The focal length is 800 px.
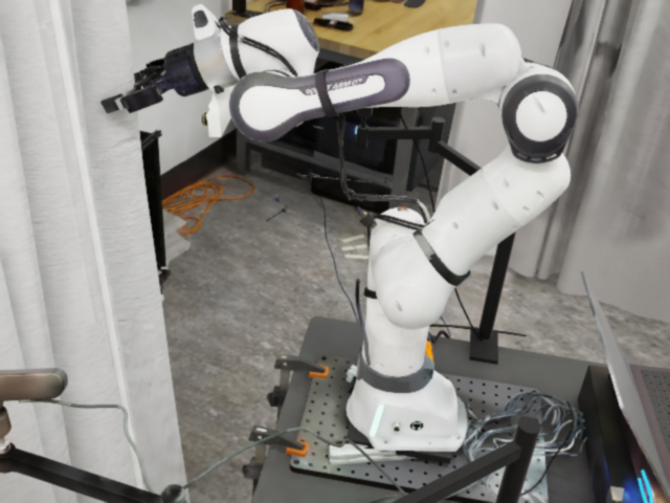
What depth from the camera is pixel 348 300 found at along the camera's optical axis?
3.152 m

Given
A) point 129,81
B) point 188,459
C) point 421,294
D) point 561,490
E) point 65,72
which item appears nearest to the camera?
point 65,72

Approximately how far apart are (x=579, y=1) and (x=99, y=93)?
202.3cm

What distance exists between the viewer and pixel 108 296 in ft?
4.286

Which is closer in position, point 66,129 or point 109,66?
point 66,129

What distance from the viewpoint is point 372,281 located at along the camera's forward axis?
136.1 centimetres

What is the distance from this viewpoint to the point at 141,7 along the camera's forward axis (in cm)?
303.7

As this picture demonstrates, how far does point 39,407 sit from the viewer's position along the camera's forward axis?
4.065 ft

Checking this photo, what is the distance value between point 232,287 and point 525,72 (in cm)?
214.1

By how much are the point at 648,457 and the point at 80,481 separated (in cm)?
80.7

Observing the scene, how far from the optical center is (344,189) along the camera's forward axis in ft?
4.171

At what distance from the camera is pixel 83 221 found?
121.0 centimetres

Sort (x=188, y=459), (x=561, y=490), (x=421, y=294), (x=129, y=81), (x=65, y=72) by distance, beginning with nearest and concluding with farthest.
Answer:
(x=65, y=72)
(x=421, y=294)
(x=129, y=81)
(x=561, y=490)
(x=188, y=459)

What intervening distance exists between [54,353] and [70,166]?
0.345m

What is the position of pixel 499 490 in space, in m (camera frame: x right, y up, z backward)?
(0.231, -0.335, -1.126)

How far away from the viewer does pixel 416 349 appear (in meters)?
1.355

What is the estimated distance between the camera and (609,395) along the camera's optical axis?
1.512 m

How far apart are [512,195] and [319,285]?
2063 mm

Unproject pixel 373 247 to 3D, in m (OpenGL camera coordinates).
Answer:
(0.063, 0.006, -1.324)

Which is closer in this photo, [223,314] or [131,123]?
[131,123]

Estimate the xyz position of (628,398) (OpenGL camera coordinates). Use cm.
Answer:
(45.9, -23.0, -125.9)

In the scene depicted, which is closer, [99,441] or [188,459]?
[99,441]

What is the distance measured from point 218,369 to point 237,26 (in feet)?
5.687
